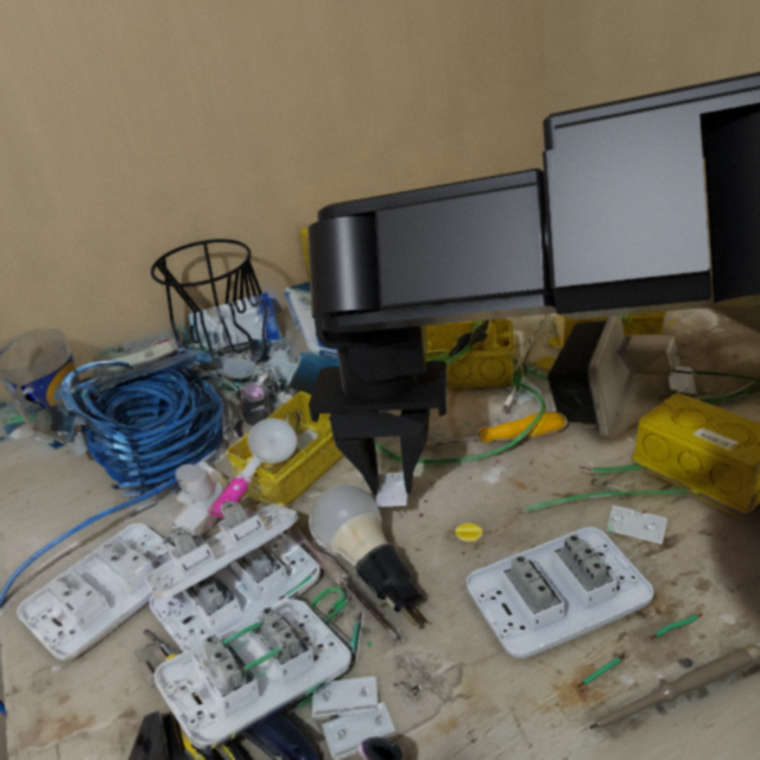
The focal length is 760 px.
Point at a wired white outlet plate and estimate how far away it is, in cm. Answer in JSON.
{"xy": [261, 647], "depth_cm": 51.8}
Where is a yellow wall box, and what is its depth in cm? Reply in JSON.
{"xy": [667, 432], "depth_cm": 61.5}
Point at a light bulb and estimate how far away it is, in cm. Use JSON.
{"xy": [337, 530], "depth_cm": 57.7}
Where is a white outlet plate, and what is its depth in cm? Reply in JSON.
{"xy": [88, 608], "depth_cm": 56.7}
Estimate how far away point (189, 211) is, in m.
0.839
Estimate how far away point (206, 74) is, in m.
0.780
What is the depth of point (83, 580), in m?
0.585
